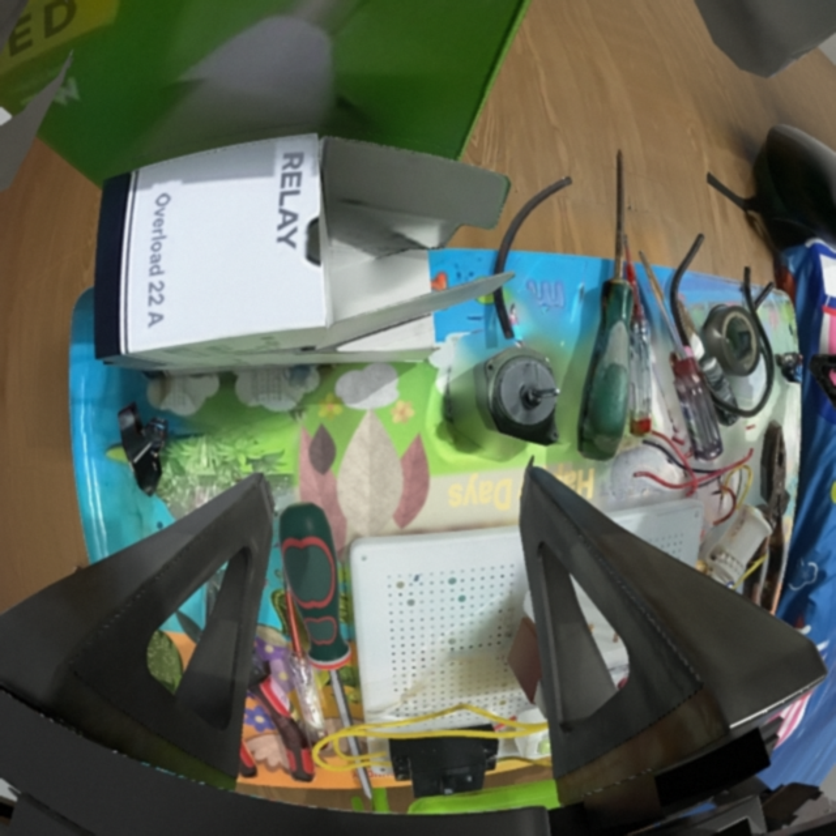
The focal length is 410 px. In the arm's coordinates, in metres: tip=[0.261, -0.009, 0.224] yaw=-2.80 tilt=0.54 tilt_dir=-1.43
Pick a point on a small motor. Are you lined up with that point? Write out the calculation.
Small motor: at (515, 412)
Where the gripper would land: (379, 440)
Error right in the picture ≈ 0.067 m
Error up in the picture ≈ 0.016 m
Picture right, in the arm's axes = (cos(yaw), sin(yaw)) = (cos(-2.80), sin(-2.80)) = (-0.942, -0.335)
Picture up, in the arm's axes = (-sin(yaw), cos(yaw)) = (0.335, -0.942)
Move = error right × picture right + error up × picture up = 0.067 × (-0.942, -0.335) + 0.016 × (0.335, -0.942) = (-0.058, -0.038) m
Goal = tip + move = (0.261, -0.009) + (-0.058, -0.038) = (0.203, -0.047) m
Length of the move = √((-0.058)² + (-0.038)²) = 0.069 m
Lined up (within 0.02 m)? 0.069 ≥ 0.02, so no
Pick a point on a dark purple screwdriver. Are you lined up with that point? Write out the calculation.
Dark purple screwdriver: at (691, 391)
Where the gripper would land: (379, 440)
Error right in the picture ≈ 0.199 m
Error up in the picture ≈ 0.030 m
Picture right, in the arm's axes = (cos(yaw), sin(yaw)) = (cos(-2.80), sin(-2.80)) = (-0.942, -0.335)
Picture up, in the arm's axes = (-sin(yaw), cos(yaw)) = (0.335, -0.942)
Move = error right × picture right + error up × picture up = 0.199 × (-0.942, -0.335) + 0.030 × (0.335, -0.942) = (-0.177, -0.095) m
Goal = tip + move = (0.261, -0.009) + (-0.177, -0.095) = (0.084, -0.104) m
Length of the move = √((-0.177)² + (-0.095)²) = 0.201 m
Lined up (within 0.02 m)? 0.201 ≥ 0.02, so no
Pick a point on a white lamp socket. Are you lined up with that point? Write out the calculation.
White lamp socket: at (729, 557)
Where the gripper would land: (379, 440)
Error right in the picture ≈ 0.250 m
Error up in the picture ≈ -0.090 m
Picture right, in the arm's axes = (cos(yaw), sin(yaw)) = (cos(-2.80), sin(-2.80)) = (-0.942, -0.335)
Picture up, in the arm's axes = (-sin(yaw), cos(yaw)) = (0.335, -0.942)
Move = error right × picture right + error up × picture up = 0.250 × (-0.942, -0.335) + (-0.090) × (0.335, -0.942) = (-0.266, 0.001) m
Goal = tip + move = (0.261, -0.009) + (-0.266, 0.001) = (-0.005, -0.008) m
Length of the move = √((-0.266)² + 0.001²) = 0.266 m
Lined up (within 0.02 m)? 0.266 ≥ 0.02, so no
